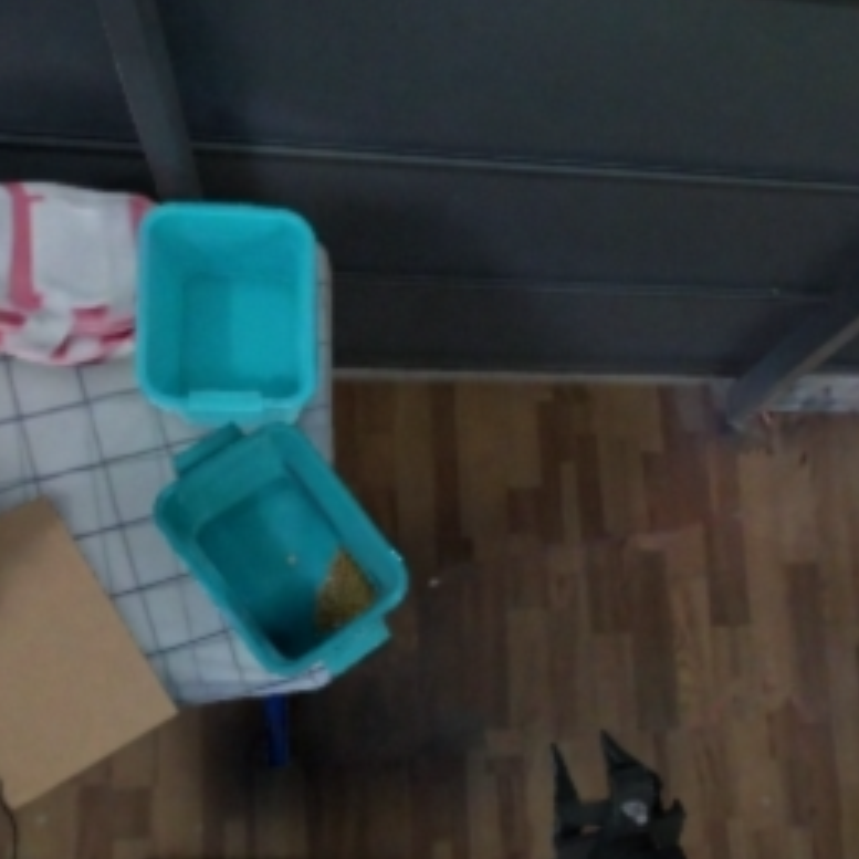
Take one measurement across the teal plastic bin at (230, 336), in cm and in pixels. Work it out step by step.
Actual span ≈ 15.0 cm
Edges: (136, 315), (317, 315)
Span in pixels = 317 − 136 = 181 px
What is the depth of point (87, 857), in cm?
153.7
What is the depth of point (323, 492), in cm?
90.2
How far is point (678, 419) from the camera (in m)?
1.903
